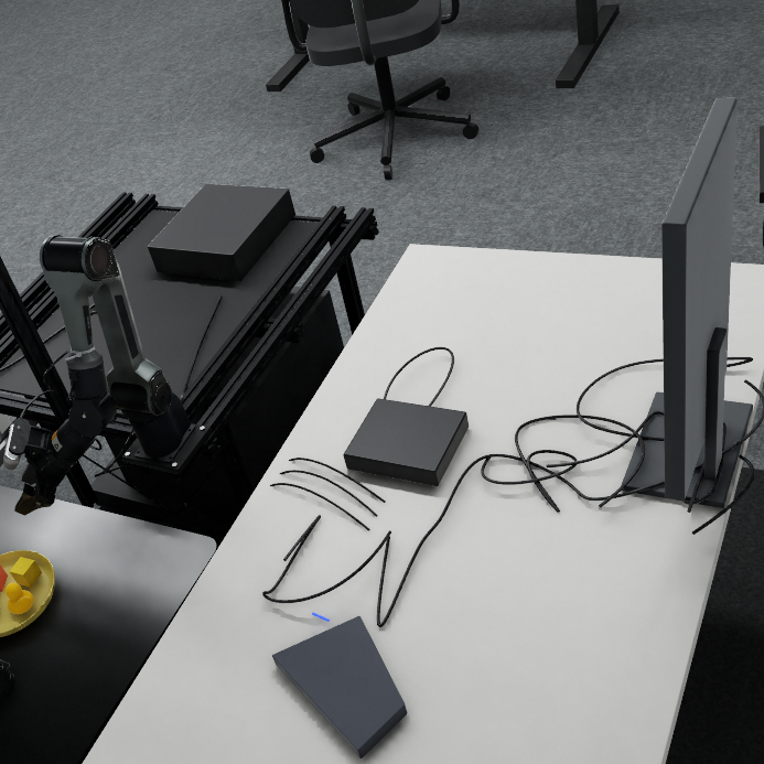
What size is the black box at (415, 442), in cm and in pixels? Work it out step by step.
True span ~ 16.4 cm
Edge pixels: (357, 431), (456, 450)
Apparent span = sqrt((456 - 357)**2 + (450 - 431)**2) = 101 px
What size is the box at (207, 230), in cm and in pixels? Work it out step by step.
True span ~ 26.1 cm
Edge pixels: (163, 228), (278, 235)
Apparent span = sqrt((278 - 163)**2 + (235 - 228)**2) = 115 px
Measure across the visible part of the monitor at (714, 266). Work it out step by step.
True span ~ 47.4 cm
Edge pixels: (679, 500), (736, 121)
Apparent span = sqrt((736 - 679)**2 + (500 - 121)**2) = 383 px
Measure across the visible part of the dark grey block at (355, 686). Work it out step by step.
True span ~ 10.8 cm
Edge pixels: (315, 707), (388, 670)
Apparent span = sqrt((388 - 315)**2 + (707 - 670)**2) = 82 px
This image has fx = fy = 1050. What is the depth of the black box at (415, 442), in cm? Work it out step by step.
Distance from the camera = focal length * true span / apparent span = 1050 * 16.4 / 101 = 170.5 cm
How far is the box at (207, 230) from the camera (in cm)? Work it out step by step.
Distance from the camera = focal length * true span / apparent span = 1050 * 26.1 / 115 = 238.3 cm
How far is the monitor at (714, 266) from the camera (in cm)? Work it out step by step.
Distance from the camera = focal length * true span / apparent span = 1050 * 47.4 / 383 = 129.9 cm
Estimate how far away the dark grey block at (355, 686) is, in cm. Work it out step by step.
Distance from the camera = focal length * true span / apparent span = 1050 * 10.8 / 82 = 138.3 cm
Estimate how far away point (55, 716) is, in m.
1.61
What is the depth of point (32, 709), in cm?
163.1
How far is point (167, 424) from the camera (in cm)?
179.4
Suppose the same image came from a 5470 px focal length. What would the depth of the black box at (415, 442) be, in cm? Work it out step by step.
Distance from the camera = focal length * true span / apparent span = 5470 * 16.4 / 101 = 888.2 cm
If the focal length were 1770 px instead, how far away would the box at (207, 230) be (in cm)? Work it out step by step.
Distance from the camera = focal length * true span / apparent span = 1770 * 26.1 / 115 = 401.7 cm
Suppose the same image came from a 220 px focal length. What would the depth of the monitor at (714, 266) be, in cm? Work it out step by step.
Distance from the camera = focal length * true span / apparent span = 220 * 47.4 / 383 = 27.2 cm
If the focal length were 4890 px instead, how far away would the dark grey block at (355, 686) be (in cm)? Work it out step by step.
Distance from the camera = focal length * true span / apparent span = 4890 * 10.8 / 82 = 644.0 cm
